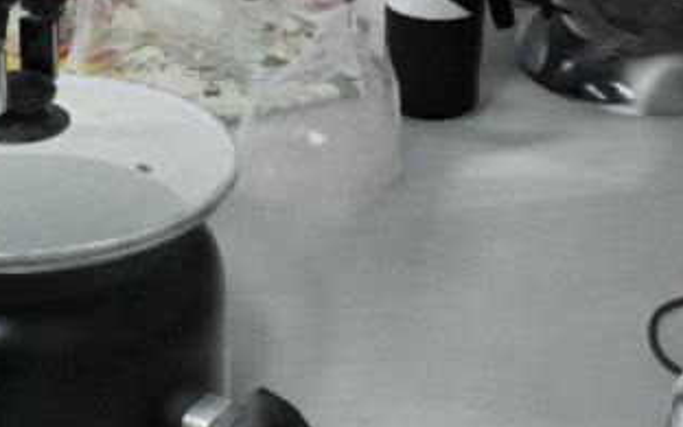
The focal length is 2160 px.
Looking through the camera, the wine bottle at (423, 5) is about 5.2 ft away.
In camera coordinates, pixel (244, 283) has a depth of 4.6 ft.
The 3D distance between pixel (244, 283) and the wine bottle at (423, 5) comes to 1.0 ft.
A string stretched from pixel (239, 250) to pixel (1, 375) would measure 1.1 ft.
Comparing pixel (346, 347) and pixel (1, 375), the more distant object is pixel (346, 347).
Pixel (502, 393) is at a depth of 4.2 ft.
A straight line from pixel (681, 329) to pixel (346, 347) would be 0.7 ft long.
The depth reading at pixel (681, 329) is 4.4 ft.
